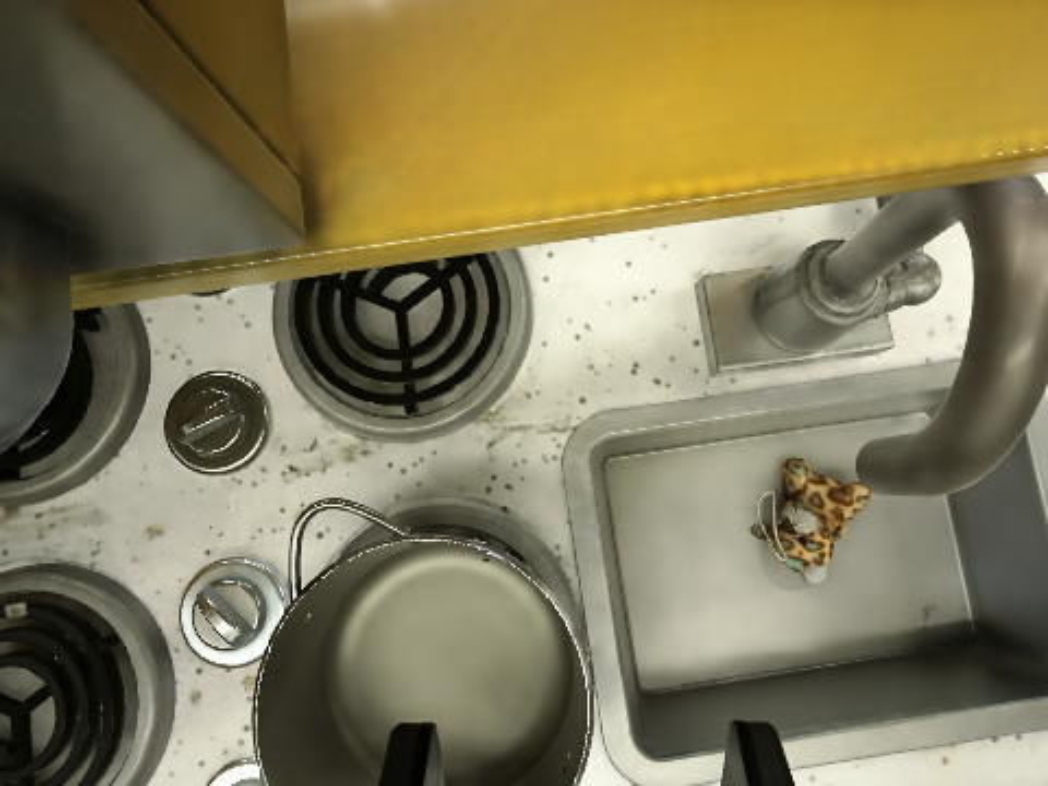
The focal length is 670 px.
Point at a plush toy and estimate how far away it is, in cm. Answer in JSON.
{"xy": [789, 531], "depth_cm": 37.4}
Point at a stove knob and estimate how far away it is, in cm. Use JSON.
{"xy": [236, 616], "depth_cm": 32.1}
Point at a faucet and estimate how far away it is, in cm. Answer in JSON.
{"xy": [1014, 385], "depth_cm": 15.7}
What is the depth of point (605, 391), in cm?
34.8
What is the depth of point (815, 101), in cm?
10.7
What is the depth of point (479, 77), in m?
0.108
